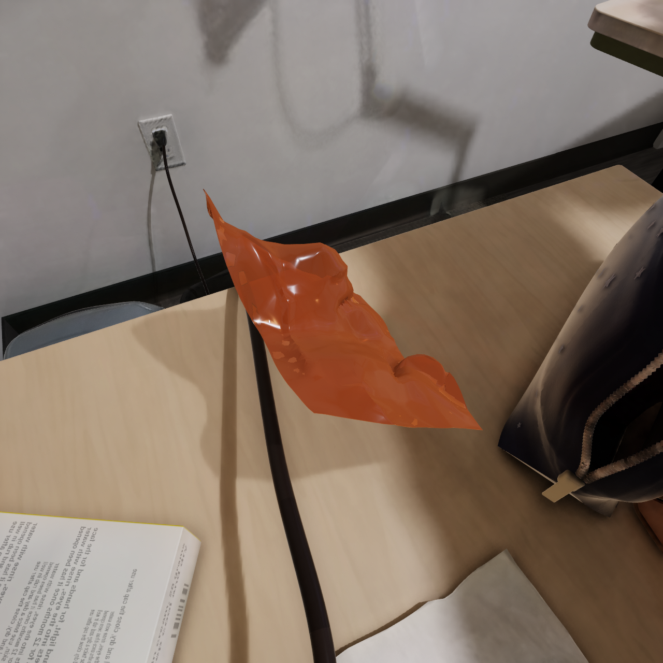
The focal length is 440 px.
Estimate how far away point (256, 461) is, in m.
0.210
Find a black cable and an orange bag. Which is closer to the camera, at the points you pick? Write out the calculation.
Black cable: at (321, 639), depth ≈ 12.3 cm
Orange bag: at (329, 366), depth ≈ 15.9 cm
Depths: 12.3 < 15.9
Closer: black cable
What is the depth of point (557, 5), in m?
1.111
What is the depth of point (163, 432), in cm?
21.7
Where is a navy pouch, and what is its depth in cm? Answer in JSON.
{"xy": [566, 390], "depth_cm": 16.3}
